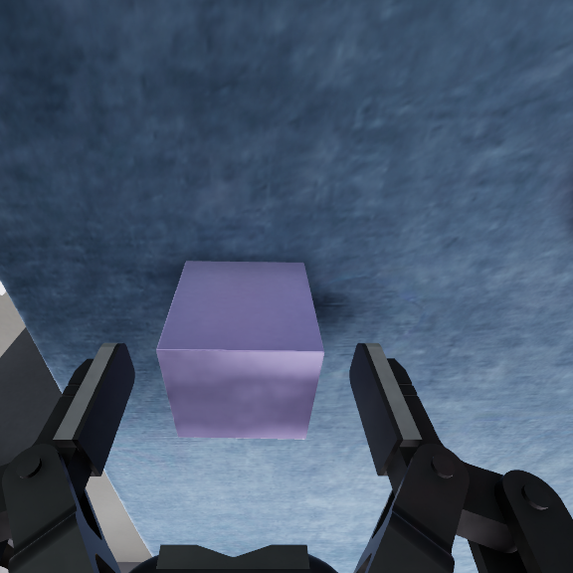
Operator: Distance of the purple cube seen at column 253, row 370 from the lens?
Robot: I'd say 9.7 cm.
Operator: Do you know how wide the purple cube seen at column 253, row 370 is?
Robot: Something like 5.0 cm.
